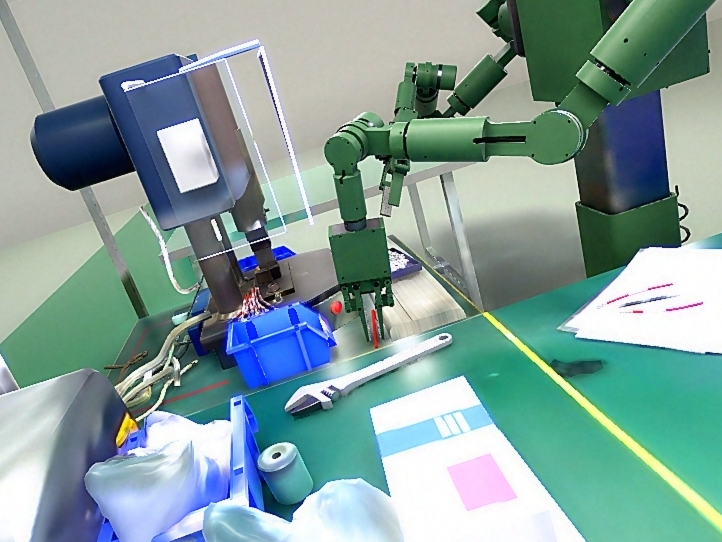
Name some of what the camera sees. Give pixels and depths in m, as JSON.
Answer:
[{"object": "press machine", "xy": [184, 138], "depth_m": 0.933}, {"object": "translucent plastic bag", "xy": [351, 528], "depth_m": 0.423}, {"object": "small plastic bag", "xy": [162, 493], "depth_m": 0.529}, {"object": "silver adjustable wrench", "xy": [319, 397], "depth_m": 0.875}]

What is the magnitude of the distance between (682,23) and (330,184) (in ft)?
6.39

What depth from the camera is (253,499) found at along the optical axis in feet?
1.94

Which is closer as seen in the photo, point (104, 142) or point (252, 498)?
point (252, 498)

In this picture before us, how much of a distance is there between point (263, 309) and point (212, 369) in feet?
0.52

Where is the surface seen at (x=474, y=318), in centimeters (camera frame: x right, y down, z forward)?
(20.1, 8.5, 101.3)

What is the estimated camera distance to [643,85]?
38.06 inches

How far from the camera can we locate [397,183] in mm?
1179

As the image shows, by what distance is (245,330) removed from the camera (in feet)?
3.46

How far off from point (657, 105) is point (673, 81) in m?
0.10

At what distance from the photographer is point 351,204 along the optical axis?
87.6 centimetres

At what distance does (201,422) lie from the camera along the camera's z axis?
936 millimetres

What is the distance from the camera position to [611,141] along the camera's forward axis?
1.08 metres

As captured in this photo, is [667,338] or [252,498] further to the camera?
[667,338]

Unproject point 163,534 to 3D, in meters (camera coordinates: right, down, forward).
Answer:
(-0.190, 0.253, 0.529)

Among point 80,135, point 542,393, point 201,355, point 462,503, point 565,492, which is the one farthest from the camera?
point 201,355

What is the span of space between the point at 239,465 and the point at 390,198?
0.70 metres

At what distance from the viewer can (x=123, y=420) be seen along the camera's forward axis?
2.429 feet
